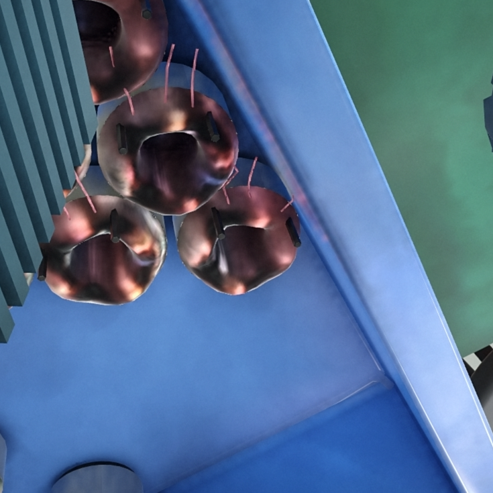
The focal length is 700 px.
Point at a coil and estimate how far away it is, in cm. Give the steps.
Pixel: (247, 230)
Edges: (193, 274), (287, 191)
Apparent span = √((287 − 193)² + (274 − 191)²) = 125 px
Real span ≈ 3.6 cm
Depth = focal length × real span / apparent span = 700 × 3.6 / 125 = 20.2 cm
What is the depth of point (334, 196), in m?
0.14
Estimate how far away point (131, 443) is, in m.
0.27
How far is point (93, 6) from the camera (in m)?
0.17
